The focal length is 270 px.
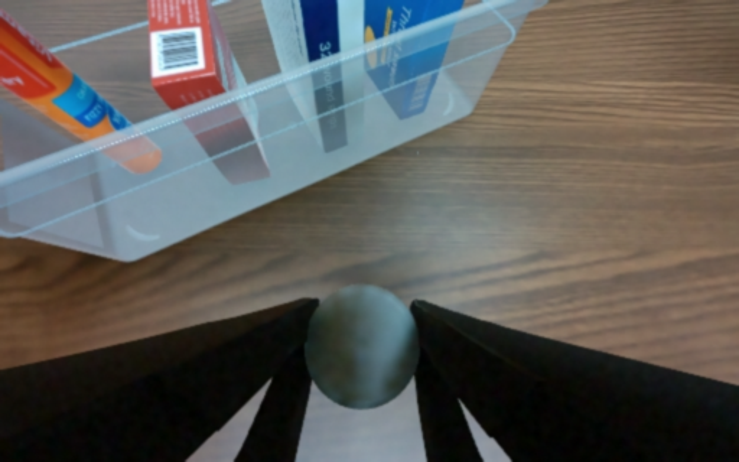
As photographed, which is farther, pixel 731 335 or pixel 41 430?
pixel 731 335

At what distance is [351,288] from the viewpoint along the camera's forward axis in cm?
7.3

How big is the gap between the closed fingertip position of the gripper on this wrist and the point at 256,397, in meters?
0.124

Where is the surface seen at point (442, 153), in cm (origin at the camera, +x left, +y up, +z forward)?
(-6.0, 6.3, 22.0)

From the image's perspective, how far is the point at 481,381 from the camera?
3.2 cm

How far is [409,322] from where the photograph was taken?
0.070m

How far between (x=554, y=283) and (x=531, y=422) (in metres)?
0.198

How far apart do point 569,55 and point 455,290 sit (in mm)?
263

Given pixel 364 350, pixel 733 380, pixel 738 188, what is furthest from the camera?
pixel 738 188

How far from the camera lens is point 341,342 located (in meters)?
0.067

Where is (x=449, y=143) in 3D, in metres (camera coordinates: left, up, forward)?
(-0.066, 0.072, 0.224)

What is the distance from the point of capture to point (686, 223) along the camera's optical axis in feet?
0.664

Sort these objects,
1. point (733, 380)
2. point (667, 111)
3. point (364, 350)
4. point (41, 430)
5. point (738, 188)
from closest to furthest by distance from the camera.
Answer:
1. point (41, 430)
2. point (364, 350)
3. point (733, 380)
4. point (738, 188)
5. point (667, 111)

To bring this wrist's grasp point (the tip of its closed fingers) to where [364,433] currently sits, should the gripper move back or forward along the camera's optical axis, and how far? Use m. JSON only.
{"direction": "forward", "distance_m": 0.072}

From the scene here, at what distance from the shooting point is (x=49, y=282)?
0.592 feet

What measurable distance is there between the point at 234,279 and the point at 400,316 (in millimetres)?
151

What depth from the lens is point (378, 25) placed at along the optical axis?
0.193 metres

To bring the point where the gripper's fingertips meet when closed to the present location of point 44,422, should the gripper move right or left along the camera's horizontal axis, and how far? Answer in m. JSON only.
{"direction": "left", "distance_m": 0.017}

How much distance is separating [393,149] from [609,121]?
19.2 cm

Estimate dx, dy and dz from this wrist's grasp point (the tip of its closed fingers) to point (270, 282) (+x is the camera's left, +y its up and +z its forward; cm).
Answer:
(6.5, -0.8, 10.0)

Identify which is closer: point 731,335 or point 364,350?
point 364,350

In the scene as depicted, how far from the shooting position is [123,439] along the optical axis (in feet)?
0.066

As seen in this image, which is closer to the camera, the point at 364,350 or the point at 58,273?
the point at 364,350

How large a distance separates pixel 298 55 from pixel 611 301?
252 millimetres

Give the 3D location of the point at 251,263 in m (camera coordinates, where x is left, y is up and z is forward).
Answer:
(0.081, -0.023, 0.187)

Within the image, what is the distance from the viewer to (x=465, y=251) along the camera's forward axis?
0.192m

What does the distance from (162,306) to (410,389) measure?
0.167m
